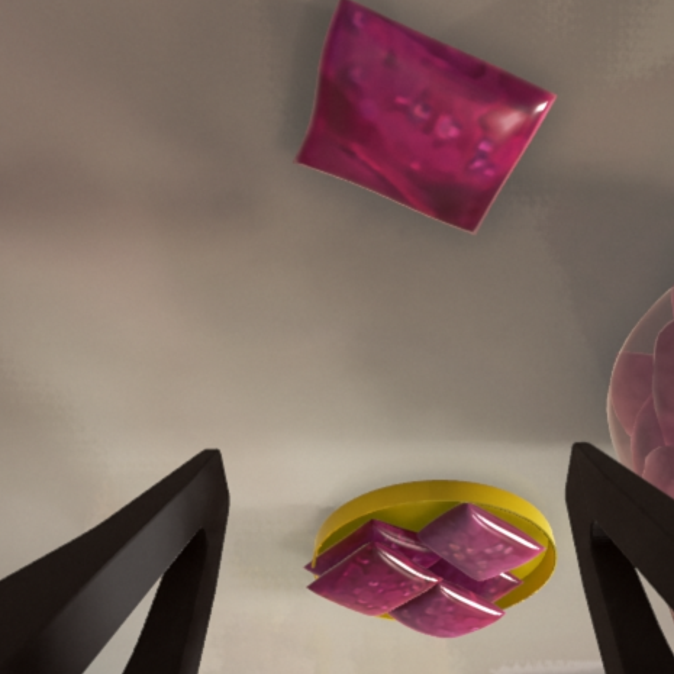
Please report the left/right offset of the magenta packet at (425, 116) from the gripper. In centimetres, please.
Answer: 0.7 centimeters to the right
Please report the left/right offset of point (361, 554) from the gripper. In centimetres, please.
Answer: 1.4 centimeters to the left
Please report the left/right offset of point (489, 555) from the gripper. In centimetres, please.
Answer: 4.2 centimeters to the right
Please report the left/right offset of point (386, 499) from the gripper. In centimetres, please.
Answer: 0.3 centimeters to the left
Need depth of the magenta packet at (425, 116) from the camera. In centimetres, please.
Answer: 14.2 centimeters
how far is point (361, 554) off the gripper line vertically in the hand cam
In centimetres, please.
Answer: 12.7 centimeters down
